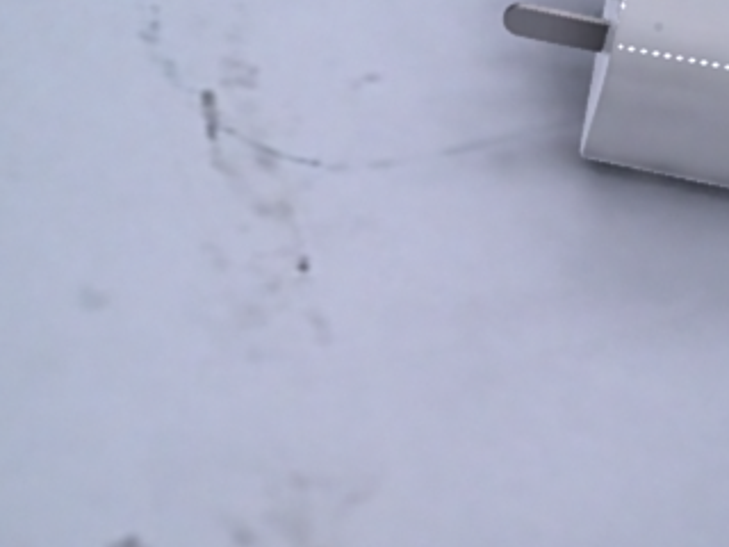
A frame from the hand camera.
Q1. How far into the scene is the point at (124, 35), counting from the camera (m)? Round it.
A1. 0.24m

Q2. Which is closer: the point at (495, 33), the point at (1, 447)?
A2. the point at (1, 447)

Q3. How far into the scene is the point at (648, 281), counting from the camera (m)? Round it.
A3. 0.22m

Q4. depth check: the point at (377, 167) beyond the point at (677, 534)? Answer yes or no.
A4. yes

